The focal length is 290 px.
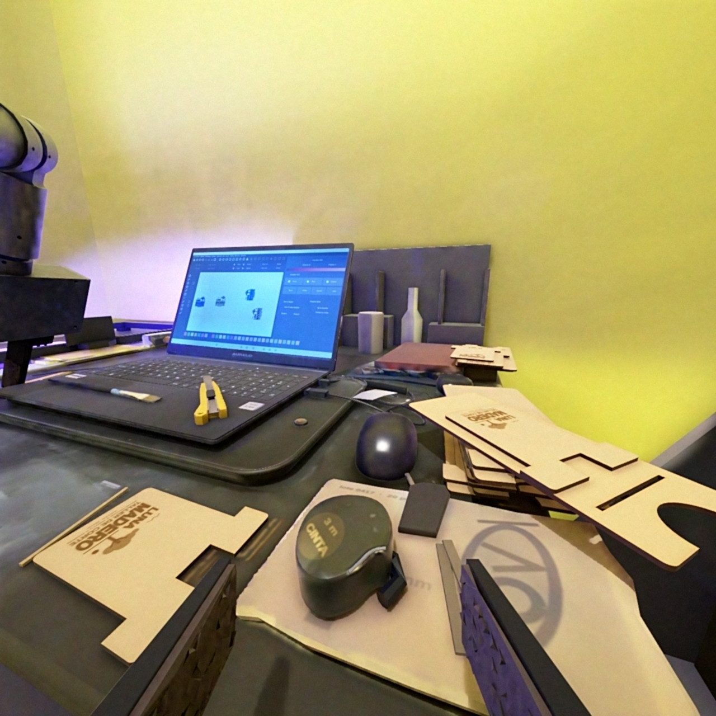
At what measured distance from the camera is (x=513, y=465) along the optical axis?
190 millimetres

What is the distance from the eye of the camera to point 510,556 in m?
0.16

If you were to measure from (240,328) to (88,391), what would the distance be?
23.3 cm

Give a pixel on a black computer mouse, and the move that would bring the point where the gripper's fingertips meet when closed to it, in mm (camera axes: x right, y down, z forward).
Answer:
(396, 432), offset (37, -12, 163)

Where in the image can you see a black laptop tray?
[274,444]

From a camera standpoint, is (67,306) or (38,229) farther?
(67,306)

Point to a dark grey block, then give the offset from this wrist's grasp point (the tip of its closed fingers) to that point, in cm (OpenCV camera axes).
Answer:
(415,521), offset (3.9, 2.3, 8.7)

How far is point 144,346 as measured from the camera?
78.2 cm

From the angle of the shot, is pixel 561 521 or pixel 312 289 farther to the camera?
pixel 312 289

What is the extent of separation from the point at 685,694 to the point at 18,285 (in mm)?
589

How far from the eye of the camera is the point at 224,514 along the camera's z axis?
199 mm

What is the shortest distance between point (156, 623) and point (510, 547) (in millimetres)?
182

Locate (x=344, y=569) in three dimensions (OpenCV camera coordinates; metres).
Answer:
(-0.006, 0.095, 0.130)

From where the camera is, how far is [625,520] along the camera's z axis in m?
0.14

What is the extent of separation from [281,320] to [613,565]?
48.5 centimetres

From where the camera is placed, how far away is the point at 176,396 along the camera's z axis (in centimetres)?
34.7

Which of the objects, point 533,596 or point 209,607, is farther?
point 533,596

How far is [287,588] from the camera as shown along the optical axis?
0.485 feet

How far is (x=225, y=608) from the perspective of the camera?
8.4 centimetres

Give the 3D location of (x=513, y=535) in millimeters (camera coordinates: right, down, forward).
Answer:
(92, 105, 172)

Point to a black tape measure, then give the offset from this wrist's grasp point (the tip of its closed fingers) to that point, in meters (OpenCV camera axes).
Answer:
[344,538], offset (-0.004, 0.014, 0.055)
